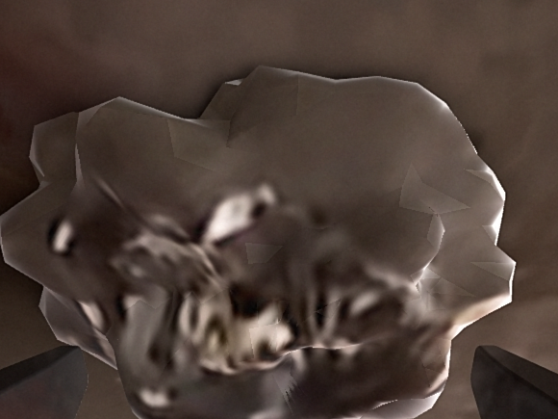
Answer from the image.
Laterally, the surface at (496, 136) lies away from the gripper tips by 1.8 in to the right.
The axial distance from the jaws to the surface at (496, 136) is 0.6 in.
